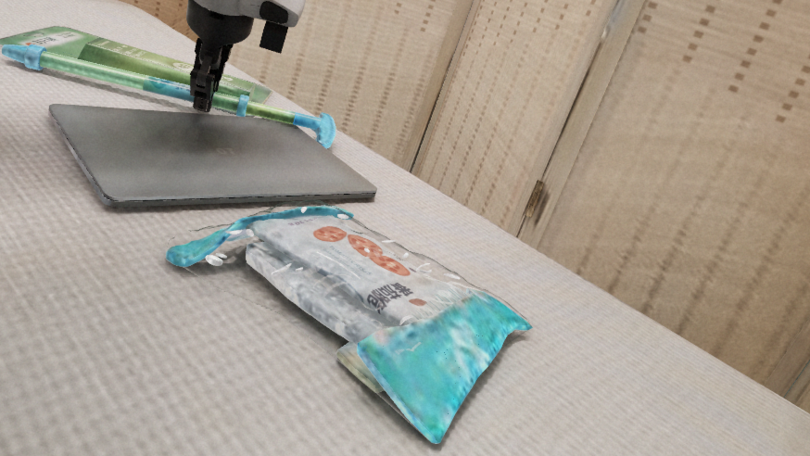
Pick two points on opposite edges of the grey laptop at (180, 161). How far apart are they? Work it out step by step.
Actual span ≈ 30.8 cm
Endpoints: (73, 154), (360, 174)
Span in the image = sqrt((360 - 73)^2 + (174 - 154)^2) = 288 px
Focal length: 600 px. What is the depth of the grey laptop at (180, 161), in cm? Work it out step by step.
Distance from the camera = focal length * actual span / span in the image = 600 * 30.8 / 288 = 64.2 cm
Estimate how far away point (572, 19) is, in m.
0.914
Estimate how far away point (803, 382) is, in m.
0.848
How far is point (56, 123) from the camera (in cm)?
60.6
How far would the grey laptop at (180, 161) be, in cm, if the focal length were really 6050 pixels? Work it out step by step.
Distance from the camera = focal length * actual span / span in the image = 6050 * 30.8 / 288 = 647.0 cm
